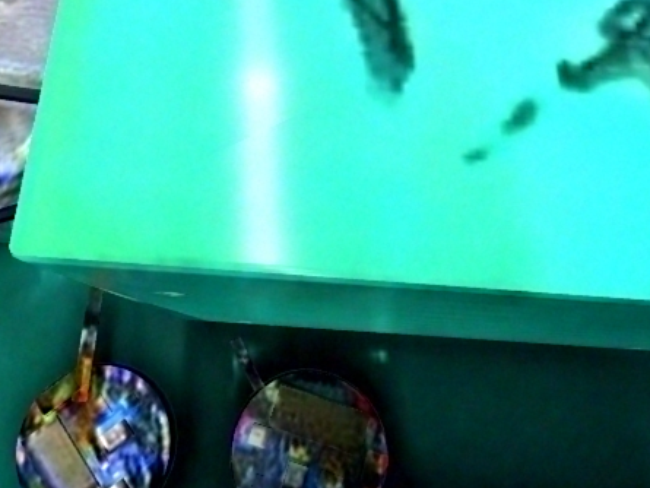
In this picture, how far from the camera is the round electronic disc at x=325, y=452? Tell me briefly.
139 millimetres.
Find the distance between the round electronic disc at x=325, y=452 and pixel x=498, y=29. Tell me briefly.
It's about 116 millimetres.
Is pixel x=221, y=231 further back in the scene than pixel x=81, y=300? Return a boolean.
False
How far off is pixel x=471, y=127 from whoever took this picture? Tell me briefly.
Roughly 66 millimetres from the viewpoint.
